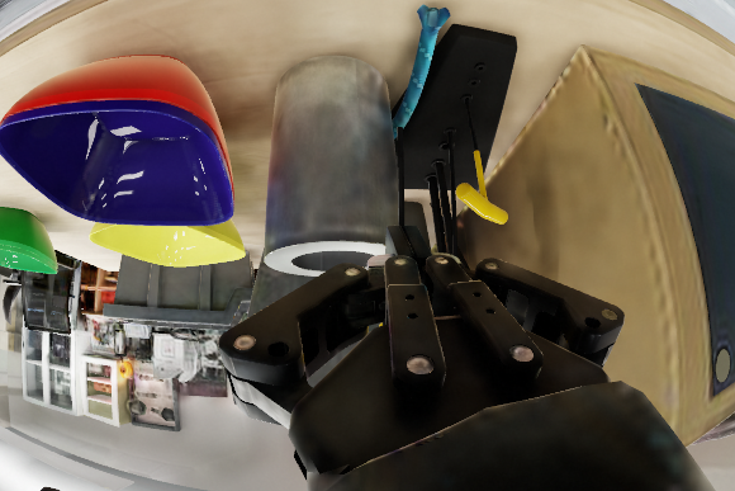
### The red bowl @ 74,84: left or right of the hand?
left

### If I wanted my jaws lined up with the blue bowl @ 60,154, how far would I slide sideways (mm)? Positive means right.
-296

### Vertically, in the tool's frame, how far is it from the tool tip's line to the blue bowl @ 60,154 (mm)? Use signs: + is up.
+51

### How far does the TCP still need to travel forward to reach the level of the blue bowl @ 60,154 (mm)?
101

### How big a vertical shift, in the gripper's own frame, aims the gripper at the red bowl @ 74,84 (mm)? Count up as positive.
+101

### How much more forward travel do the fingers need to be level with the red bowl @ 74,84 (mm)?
31

